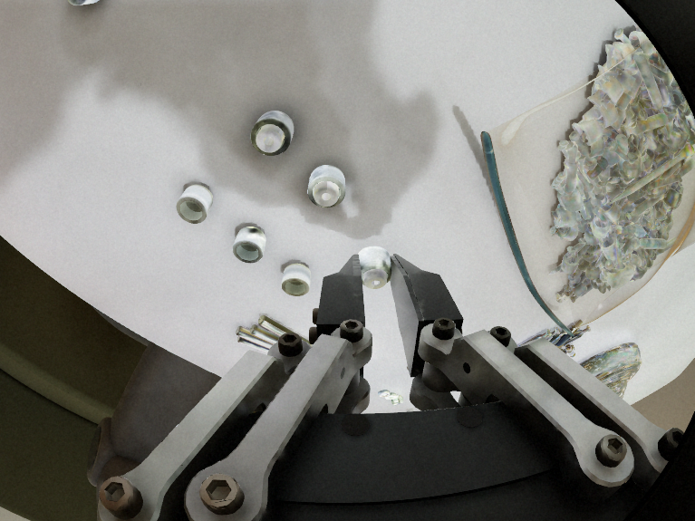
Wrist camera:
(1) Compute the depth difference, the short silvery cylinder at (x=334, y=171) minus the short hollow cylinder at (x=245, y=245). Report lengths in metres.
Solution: -0.027 m
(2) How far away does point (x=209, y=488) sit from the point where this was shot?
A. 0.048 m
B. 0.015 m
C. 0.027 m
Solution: C
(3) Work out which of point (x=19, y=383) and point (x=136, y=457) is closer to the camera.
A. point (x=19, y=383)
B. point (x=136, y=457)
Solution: B
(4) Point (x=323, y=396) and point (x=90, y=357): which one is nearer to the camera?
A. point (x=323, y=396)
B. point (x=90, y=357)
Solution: A
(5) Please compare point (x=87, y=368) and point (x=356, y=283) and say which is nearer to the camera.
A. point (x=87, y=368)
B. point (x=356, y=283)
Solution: B
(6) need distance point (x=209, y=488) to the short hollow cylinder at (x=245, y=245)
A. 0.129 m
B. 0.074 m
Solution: A
